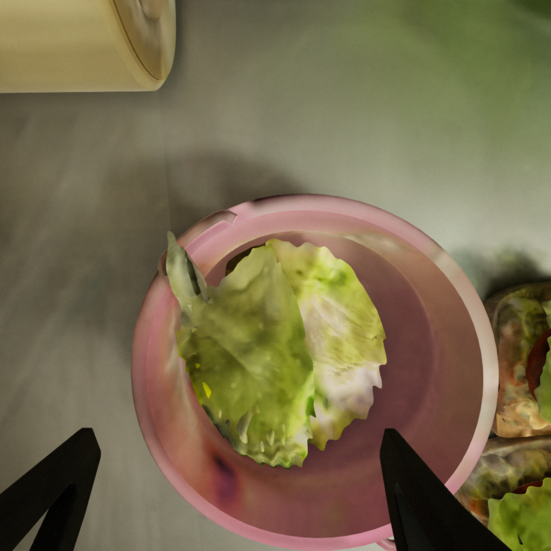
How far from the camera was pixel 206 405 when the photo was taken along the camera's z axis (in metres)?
0.197

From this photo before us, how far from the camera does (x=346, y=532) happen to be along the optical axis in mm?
163

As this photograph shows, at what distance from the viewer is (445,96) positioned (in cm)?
22.5

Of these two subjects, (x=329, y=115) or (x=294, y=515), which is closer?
(x=294, y=515)

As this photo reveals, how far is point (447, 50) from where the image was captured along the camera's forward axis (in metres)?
0.223

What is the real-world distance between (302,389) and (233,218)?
98 mm

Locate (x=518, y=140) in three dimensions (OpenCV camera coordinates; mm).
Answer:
(151, -84, 227)

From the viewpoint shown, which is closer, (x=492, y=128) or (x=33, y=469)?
(x=33, y=469)

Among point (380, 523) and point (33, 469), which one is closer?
point (33, 469)

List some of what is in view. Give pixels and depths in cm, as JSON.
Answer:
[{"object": "pale green lettuce", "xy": [269, 424], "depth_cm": 19.3}]

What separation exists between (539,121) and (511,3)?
0.072m

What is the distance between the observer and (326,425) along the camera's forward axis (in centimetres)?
20.8

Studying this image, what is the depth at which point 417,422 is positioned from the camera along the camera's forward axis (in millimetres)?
190

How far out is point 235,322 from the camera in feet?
0.554

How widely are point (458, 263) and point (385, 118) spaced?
10.2 centimetres

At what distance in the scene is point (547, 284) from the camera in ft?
0.733

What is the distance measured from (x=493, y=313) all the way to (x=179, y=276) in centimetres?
19.2

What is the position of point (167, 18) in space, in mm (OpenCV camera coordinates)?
(-59, -140, 200)
